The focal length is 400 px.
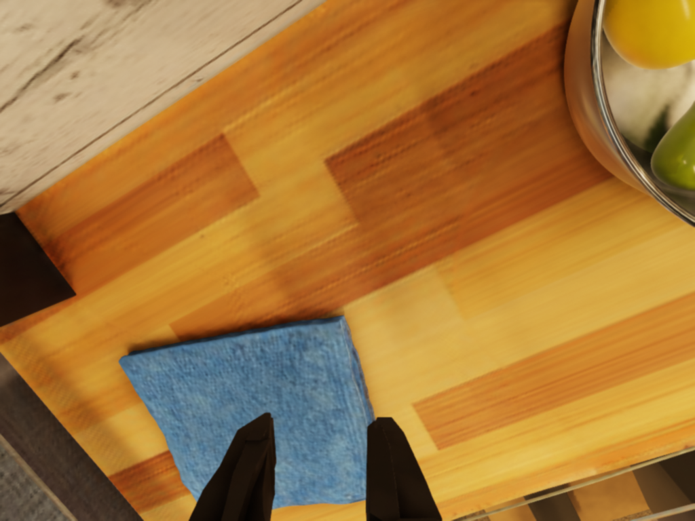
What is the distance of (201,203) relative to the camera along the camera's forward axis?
171 mm

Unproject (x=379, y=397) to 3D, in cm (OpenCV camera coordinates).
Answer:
(1.5, 6.5, 19.3)

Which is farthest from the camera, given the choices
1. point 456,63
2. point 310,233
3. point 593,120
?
point 310,233

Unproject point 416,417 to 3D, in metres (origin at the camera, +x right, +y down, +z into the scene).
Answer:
(0.033, 0.076, 0.194)

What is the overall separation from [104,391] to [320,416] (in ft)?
0.369

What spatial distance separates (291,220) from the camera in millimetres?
170

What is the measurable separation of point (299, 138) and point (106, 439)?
0.189 m

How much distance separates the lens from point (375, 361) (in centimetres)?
18.7

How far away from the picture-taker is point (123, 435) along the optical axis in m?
0.213

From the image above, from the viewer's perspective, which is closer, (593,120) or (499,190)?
(593,120)

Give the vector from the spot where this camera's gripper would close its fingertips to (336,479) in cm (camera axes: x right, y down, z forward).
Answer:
(0.4, 4.5, 6.3)

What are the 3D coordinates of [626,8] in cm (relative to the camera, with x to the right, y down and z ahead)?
(7.8, -7.1, 11.3)

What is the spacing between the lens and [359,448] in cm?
19.2

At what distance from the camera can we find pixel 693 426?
0.183m

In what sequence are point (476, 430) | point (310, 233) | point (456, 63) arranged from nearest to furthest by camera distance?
1. point (456, 63)
2. point (310, 233)
3. point (476, 430)

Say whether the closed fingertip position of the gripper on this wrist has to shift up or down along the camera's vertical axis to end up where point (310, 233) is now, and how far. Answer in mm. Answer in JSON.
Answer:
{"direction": "up", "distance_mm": 75}

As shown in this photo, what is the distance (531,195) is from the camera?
0.521ft

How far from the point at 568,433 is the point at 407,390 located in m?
0.078

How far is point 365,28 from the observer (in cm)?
14.6

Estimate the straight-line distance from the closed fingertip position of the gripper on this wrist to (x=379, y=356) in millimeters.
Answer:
59

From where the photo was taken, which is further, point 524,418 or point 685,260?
point 524,418

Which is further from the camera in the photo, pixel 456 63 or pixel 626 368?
pixel 626 368

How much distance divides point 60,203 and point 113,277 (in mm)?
38

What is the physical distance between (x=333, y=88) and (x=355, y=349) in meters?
0.111

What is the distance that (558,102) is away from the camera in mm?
148

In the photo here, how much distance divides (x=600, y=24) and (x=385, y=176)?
81mm

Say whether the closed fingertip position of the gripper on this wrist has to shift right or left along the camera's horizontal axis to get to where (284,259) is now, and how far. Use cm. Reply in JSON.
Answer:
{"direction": "left", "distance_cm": 1.9}
